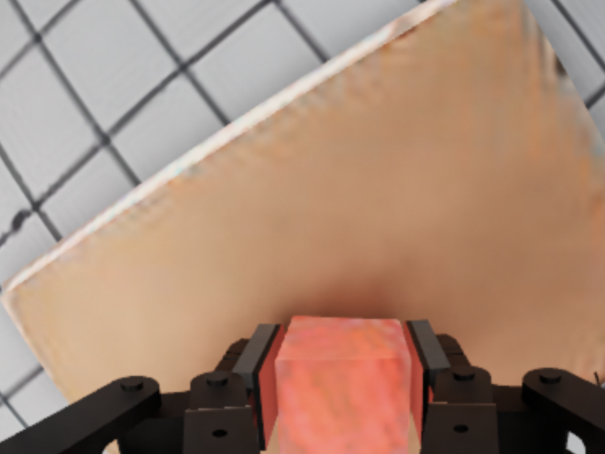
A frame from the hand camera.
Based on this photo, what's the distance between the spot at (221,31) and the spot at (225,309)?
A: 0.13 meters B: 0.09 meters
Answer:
B
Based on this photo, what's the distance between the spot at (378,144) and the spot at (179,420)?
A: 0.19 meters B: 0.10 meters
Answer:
B
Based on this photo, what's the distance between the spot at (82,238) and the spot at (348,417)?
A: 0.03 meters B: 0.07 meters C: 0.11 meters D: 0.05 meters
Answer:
C
